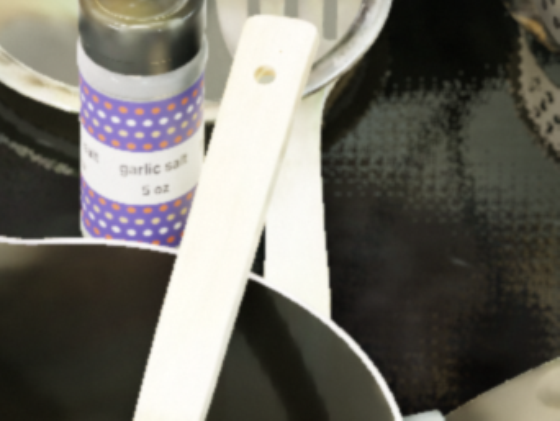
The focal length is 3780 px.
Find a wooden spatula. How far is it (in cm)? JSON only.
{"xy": [236, 225], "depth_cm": 120.6}
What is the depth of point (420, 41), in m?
1.469
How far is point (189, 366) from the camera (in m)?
1.184
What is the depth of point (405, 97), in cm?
144.2
